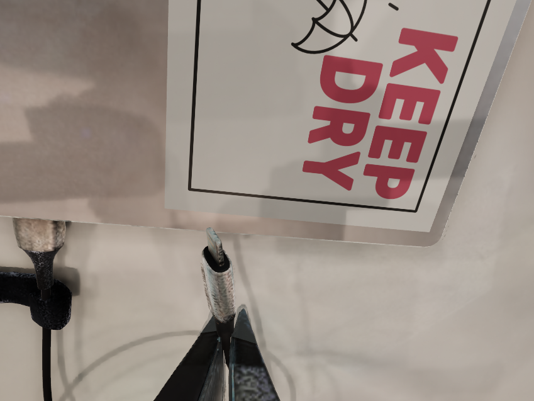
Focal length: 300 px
How far forward of the tool tip is the black charging cable near (48, 374), along the tool axis?
=> 18 millimetres
lateral offset of the black charging cable near (48, 374) from the gripper fingers?
=> 82 millimetres left
